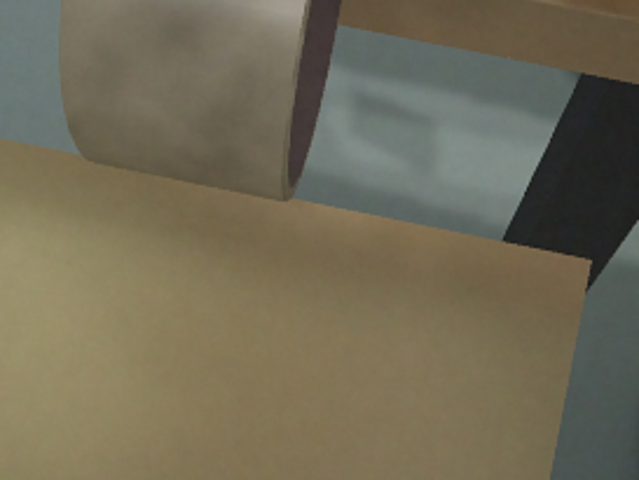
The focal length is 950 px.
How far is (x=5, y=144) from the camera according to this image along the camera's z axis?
0.239m

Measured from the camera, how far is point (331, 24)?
0.850ft

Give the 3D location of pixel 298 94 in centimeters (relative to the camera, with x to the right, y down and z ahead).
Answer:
(-0.6, -3.9, 25.9)

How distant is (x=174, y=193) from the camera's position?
0.770ft

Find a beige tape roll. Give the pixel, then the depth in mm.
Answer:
(225, 57), 186 mm

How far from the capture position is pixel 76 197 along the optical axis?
0.232m

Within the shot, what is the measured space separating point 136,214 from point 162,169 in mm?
22

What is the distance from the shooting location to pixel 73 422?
206 millimetres

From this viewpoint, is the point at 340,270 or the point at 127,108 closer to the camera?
the point at 127,108

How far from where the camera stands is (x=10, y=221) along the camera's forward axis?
228 millimetres

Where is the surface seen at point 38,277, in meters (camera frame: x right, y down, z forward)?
(-0.065, 0.009, 0.222)

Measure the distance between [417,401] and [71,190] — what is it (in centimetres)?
9.8

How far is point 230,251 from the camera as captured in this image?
0.228 metres

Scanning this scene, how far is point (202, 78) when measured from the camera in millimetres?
188

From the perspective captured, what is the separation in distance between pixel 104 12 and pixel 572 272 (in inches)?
4.88

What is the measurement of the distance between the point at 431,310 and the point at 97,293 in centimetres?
7.8
